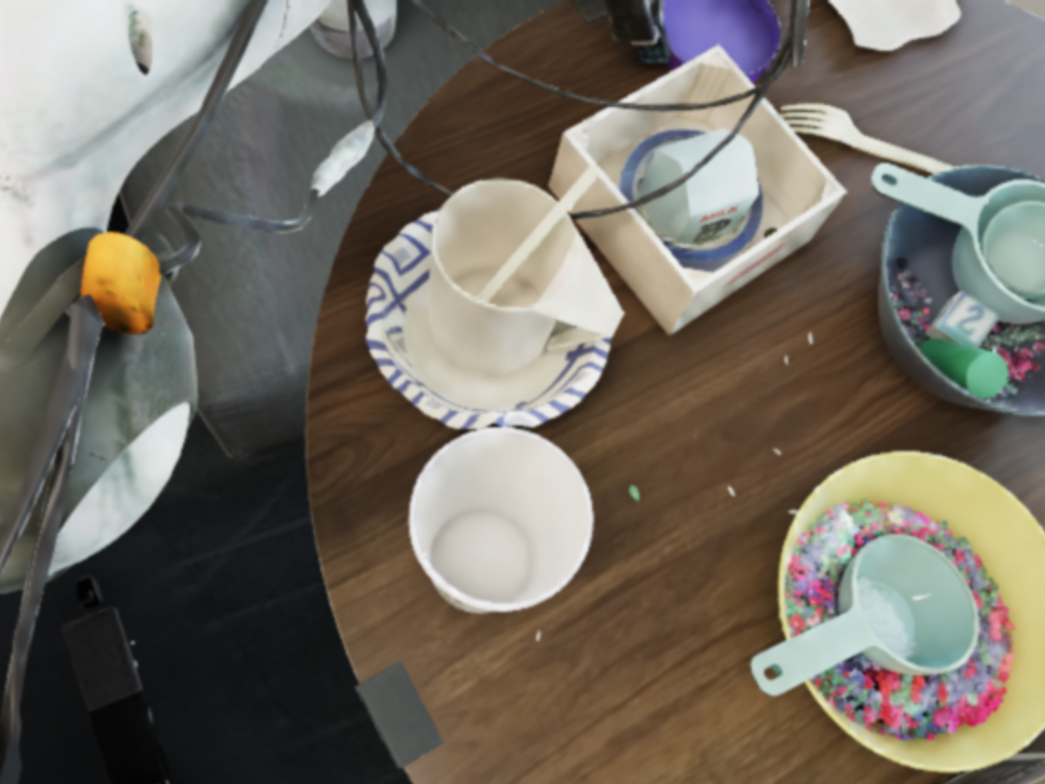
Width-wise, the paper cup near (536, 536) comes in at 8.7 cm.
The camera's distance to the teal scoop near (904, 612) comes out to 59.6 cm.
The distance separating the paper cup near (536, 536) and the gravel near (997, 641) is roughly 27.7 cm.
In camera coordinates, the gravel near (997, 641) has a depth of 58.5 cm.
